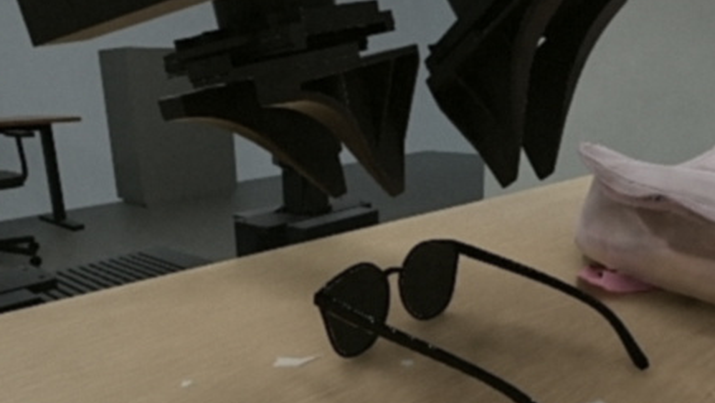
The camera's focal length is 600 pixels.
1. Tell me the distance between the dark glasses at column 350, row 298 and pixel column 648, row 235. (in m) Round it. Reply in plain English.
The 3D distance between the dark glasses at column 350, row 298 and pixel column 648, row 235 comes to 0.24 m.
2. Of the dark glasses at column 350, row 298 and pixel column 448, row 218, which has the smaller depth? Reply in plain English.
Between the dark glasses at column 350, row 298 and pixel column 448, row 218, the one that comes first in depth is the dark glasses at column 350, row 298.
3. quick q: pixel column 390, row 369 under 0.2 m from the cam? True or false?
False
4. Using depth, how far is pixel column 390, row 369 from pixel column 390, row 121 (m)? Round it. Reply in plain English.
The estimated distance from pixel column 390, row 121 to pixel column 390, row 369 is 0.15 m.
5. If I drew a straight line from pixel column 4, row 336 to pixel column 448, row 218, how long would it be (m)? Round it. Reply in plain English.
Pixel column 448, row 218 lies at a distance from pixel column 4, row 336 of about 0.50 m.
